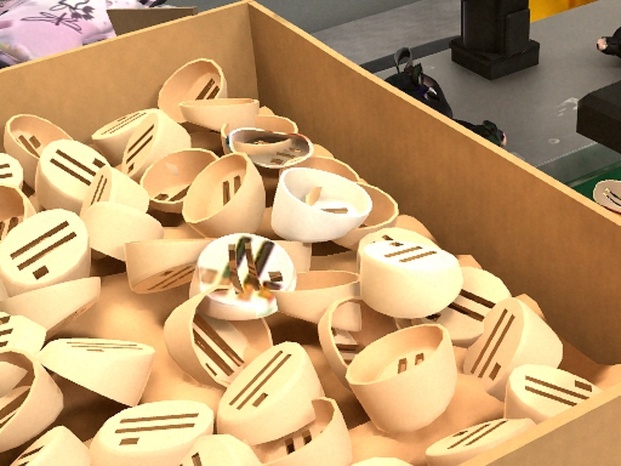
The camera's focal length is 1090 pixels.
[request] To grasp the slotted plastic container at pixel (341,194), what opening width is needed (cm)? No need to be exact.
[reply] 6 cm
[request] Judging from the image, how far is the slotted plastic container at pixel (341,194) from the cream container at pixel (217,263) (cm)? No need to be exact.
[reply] 11 cm
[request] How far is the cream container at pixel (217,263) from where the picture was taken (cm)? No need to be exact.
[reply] 61 cm
